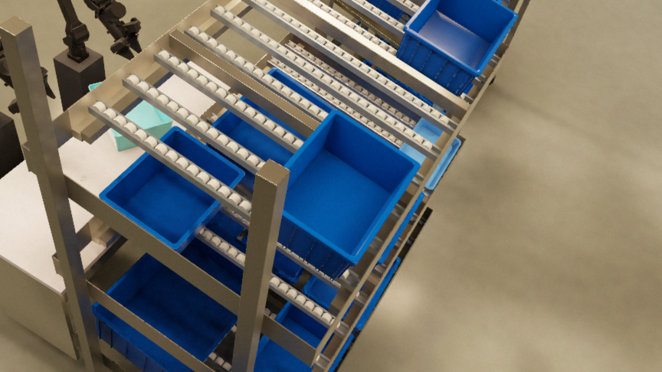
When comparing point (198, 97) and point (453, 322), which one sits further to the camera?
point (453, 322)

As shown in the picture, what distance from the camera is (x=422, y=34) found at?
7.905 feet

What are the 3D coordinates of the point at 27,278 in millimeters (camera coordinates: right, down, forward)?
(-1059, 323, 2322)

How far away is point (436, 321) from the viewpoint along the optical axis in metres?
3.066

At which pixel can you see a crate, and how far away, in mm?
[344,184], 1919 mm

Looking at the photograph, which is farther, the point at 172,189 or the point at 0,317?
the point at 0,317

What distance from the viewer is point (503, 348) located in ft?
9.957

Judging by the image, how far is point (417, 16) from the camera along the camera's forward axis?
222.3cm

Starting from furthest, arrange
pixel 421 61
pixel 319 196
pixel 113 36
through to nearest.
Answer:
pixel 113 36 > pixel 421 61 > pixel 319 196

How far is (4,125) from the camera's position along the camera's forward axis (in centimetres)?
246.7

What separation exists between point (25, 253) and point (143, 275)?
0.455 m

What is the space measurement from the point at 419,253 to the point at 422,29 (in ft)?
4.113

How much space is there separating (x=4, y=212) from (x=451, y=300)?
1.947 meters

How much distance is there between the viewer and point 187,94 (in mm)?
2808

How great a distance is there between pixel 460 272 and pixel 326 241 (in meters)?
1.795

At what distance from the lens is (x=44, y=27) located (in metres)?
3.894

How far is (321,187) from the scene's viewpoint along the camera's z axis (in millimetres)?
1888

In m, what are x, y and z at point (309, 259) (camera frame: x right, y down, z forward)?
(-0.056, 0.188, 1.722)
